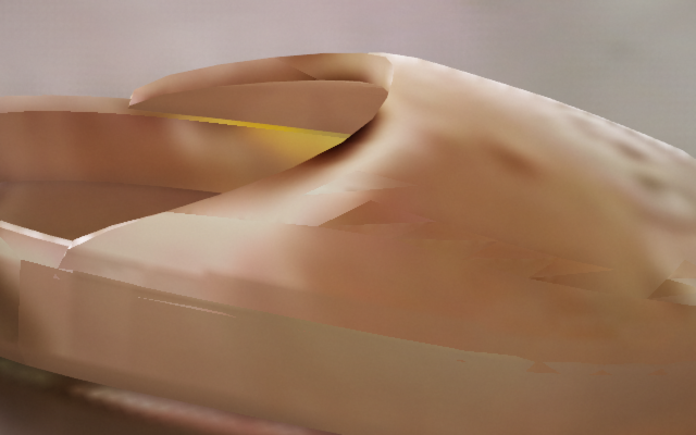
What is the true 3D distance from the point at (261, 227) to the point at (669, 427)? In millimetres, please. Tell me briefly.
Around 117 mm.

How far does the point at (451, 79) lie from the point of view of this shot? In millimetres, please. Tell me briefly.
The camera is 571 mm from the point at (451, 79).

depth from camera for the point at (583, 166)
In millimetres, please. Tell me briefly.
554 mm.

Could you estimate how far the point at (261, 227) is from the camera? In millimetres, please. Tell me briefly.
Roughly 536 mm from the viewpoint.

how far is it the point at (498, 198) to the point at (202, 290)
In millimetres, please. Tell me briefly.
Around 77 mm, point to point.

